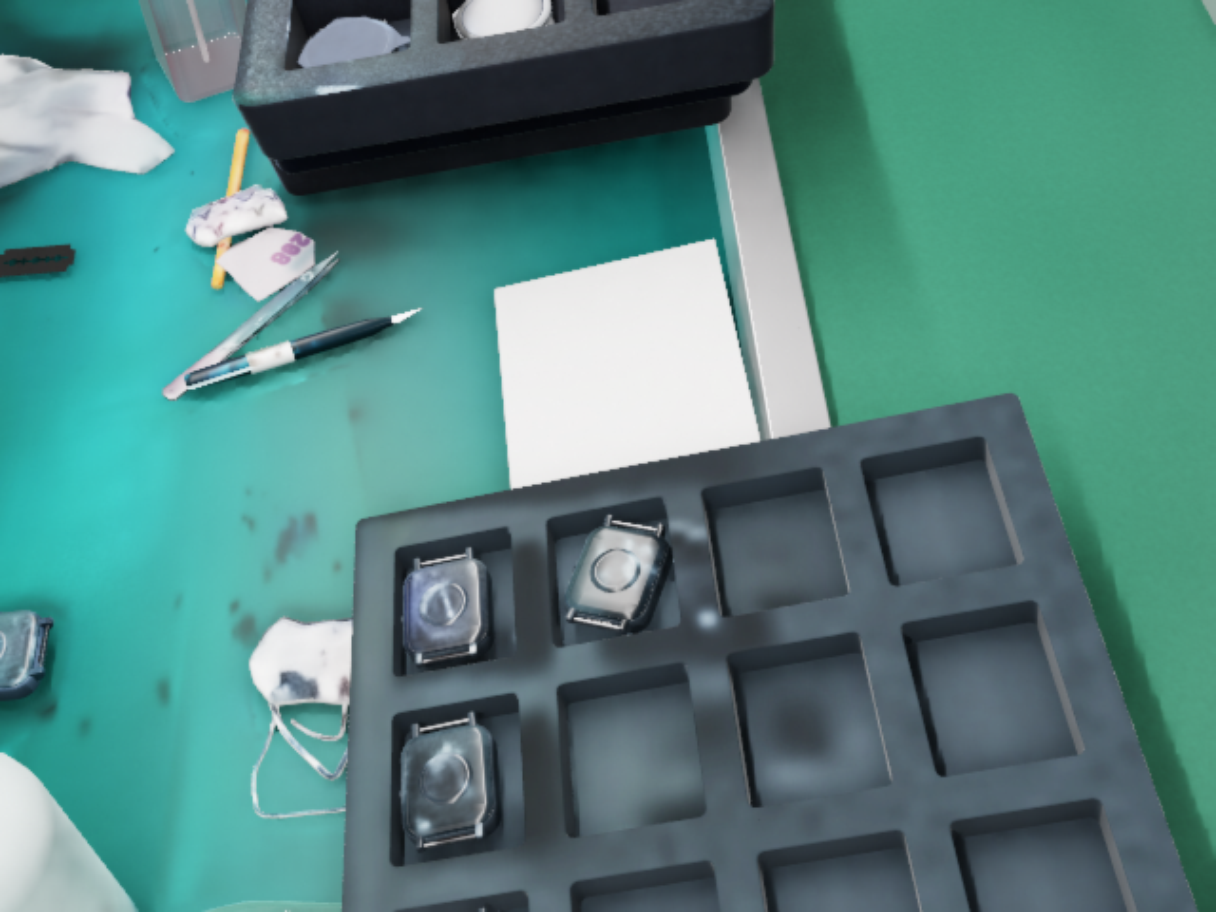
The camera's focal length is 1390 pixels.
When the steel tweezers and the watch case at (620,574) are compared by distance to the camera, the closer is the watch case.
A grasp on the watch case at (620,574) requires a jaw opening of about 4.0 centimeters.
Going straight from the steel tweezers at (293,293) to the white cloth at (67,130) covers 21.0 centimeters.
